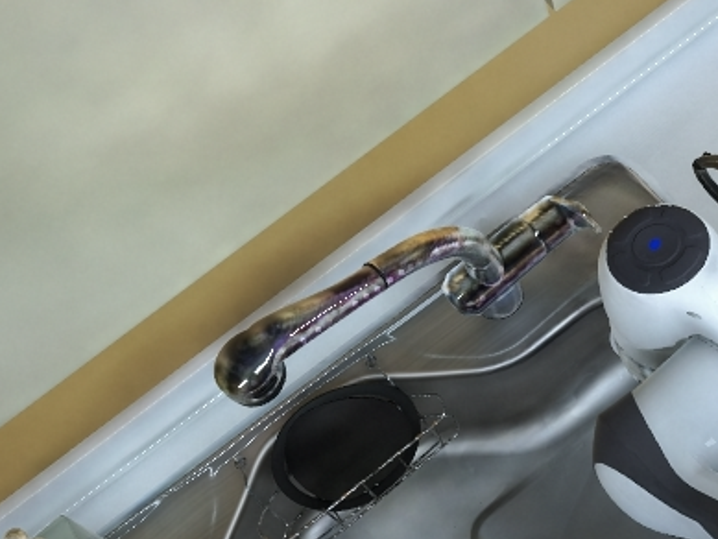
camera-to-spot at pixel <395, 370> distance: 1.4m
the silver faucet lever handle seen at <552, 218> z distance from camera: 1.3m
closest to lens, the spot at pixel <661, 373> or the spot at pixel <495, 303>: The spot at pixel <661, 373>
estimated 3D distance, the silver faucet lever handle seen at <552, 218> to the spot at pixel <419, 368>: 0.2m
